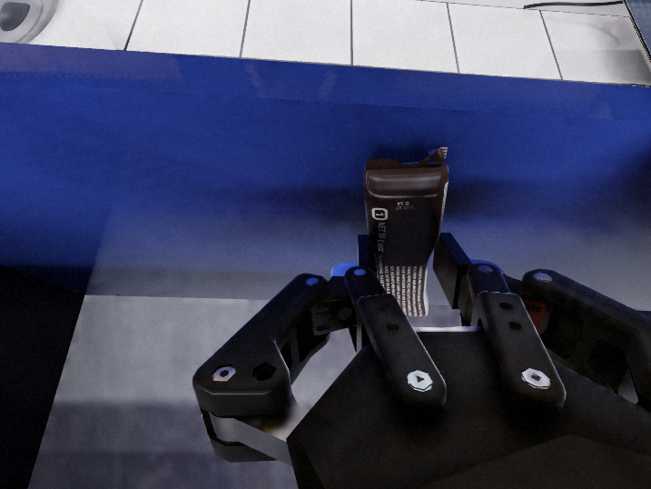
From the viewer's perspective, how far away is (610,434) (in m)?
0.065

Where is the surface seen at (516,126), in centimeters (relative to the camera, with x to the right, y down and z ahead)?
(7.3, -4.5, 12.5)

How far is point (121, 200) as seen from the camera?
188 millimetres

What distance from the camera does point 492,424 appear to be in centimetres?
6.9

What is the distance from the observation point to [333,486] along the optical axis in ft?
0.195

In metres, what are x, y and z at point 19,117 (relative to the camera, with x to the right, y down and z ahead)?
(-0.117, -0.048, 0.130)

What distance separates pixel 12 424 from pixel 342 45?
0.705 metres

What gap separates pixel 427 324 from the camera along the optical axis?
0.416 m

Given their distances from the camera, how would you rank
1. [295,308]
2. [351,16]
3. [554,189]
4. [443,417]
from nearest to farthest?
[443,417] < [295,308] < [554,189] < [351,16]

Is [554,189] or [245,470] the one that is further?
[245,470]

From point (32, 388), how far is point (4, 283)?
0.381 feet

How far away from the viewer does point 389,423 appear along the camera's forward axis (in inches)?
2.76

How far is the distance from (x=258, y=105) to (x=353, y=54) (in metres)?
0.587

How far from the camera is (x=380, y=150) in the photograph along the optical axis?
140 millimetres

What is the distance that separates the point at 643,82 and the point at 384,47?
0.508m

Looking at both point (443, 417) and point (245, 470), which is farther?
point (245, 470)

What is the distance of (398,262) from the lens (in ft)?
0.534
